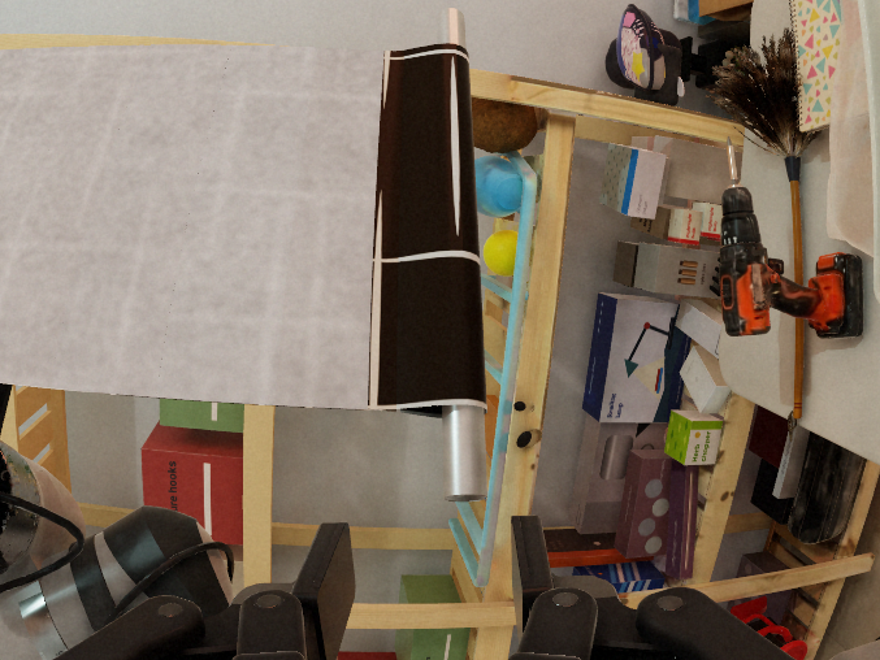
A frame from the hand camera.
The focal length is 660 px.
In the wrist view, the vertical jog that puts the tool tip in line with the partly rolled sheet at pixel (43, 191) is 9.5 cm up.
The in-plane displacement between the gripper axis and the spot at pixel (245, 370) amounts to 4.9 cm to the left and 4.4 cm up.
Relative to the jaws, the side-to-side position of the partly rolled sheet at pixel (43, 191) is 12.6 cm to the left.
The spot at pixel (1, 489) lies to the gripper's left.
